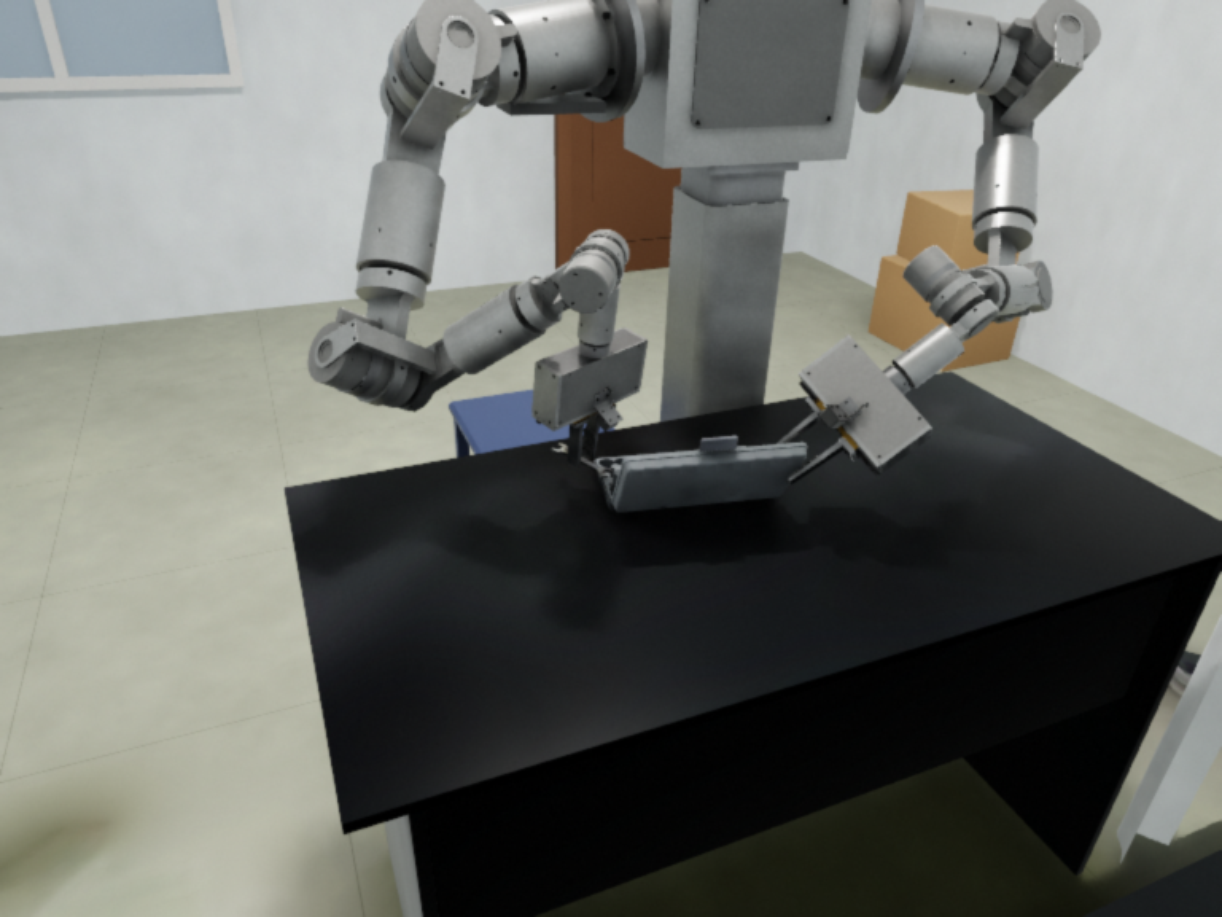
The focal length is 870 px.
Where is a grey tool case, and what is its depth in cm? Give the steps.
Location: (735, 481)
Endpoints: (600, 481), (803, 461)
Size in the image = √((803 − 600)² + (481 − 461)²) = 204 px
True size ≈ 28.8 cm
Depth = focal length × true size ÷ size in the image = 870 × 28.8 ÷ 204 = 122.8 cm
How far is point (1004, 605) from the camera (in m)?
1.04
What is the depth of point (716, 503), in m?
1.23
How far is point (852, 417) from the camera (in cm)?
110.8
